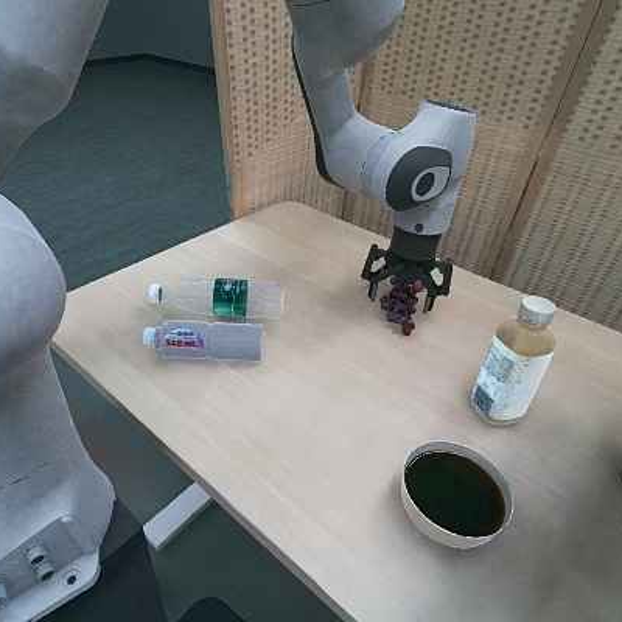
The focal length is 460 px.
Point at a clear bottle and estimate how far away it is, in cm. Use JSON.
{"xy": [206, 300], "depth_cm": 75.8}
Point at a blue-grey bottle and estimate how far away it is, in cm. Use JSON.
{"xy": [176, 341], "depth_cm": 67.6}
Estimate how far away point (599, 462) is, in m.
0.598
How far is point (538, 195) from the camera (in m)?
1.116
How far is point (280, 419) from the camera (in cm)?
62.9
